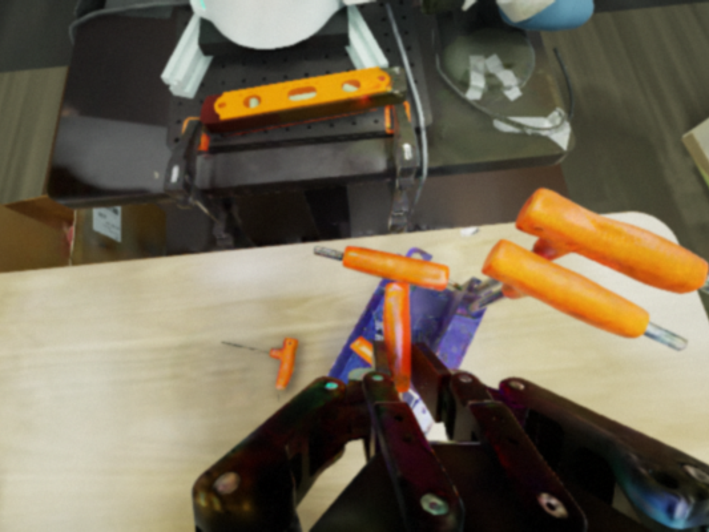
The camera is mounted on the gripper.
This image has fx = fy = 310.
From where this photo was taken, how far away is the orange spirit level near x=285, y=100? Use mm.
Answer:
334 millimeters
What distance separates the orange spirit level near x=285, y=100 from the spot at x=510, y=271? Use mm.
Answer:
289 millimeters
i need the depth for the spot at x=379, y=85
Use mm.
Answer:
328 millimeters
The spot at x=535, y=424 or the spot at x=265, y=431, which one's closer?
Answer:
The spot at x=265, y=431
